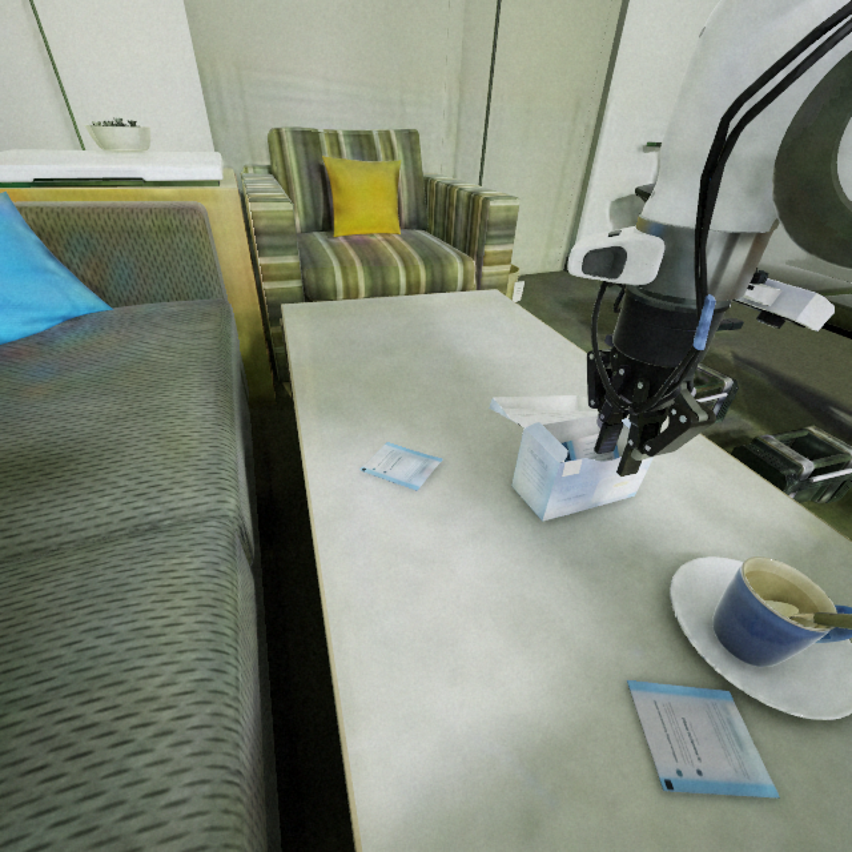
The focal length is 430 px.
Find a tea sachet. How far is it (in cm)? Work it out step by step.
Location: (720, 763)
Opposite edges: (700, 793), (706, 688)
Span in the image = sqrt((706 - 700)**2 + (793 - 688)**2) = 105 px
Actual span ~ 7.3 cm
Depth = focal length * actual span / span in the image = 430 * 7.3 / 105 = 29.9 cm
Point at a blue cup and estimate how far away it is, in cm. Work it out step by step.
Location: (758, 630)
Opposite edges: (753, 665), (810, 579)
Span in the image = sqrt((810 - 753)**2 + (665 - 579)**2) = 103 px
Actual span ~ 8.1 cm
Depth = focal length * actual span / span in the image = 430 * 8.1 / 103 = 33.8 cm
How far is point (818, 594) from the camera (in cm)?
33.1
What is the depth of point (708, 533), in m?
0.470
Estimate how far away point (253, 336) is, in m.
1.335
